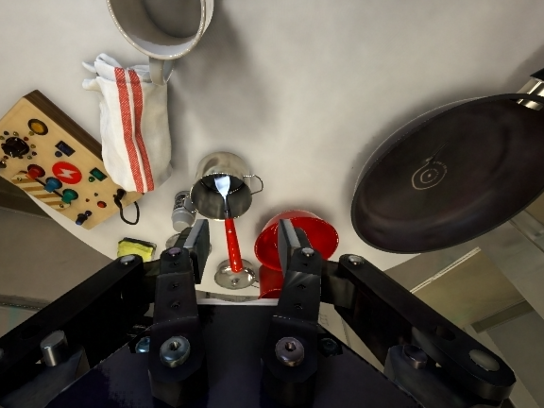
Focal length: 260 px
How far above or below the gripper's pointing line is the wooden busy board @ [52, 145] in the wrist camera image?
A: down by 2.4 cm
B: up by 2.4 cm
B

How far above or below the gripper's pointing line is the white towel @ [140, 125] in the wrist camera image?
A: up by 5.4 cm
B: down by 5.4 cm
A

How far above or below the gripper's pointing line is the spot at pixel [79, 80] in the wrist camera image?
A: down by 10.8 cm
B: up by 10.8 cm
B

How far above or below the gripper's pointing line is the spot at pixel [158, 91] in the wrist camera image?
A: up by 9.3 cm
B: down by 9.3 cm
A

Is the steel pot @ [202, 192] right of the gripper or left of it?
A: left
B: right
A

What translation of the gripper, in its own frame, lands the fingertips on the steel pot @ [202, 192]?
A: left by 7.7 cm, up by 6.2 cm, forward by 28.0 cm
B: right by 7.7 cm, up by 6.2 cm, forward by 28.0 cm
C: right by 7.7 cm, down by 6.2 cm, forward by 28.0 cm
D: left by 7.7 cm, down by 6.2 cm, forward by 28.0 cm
D

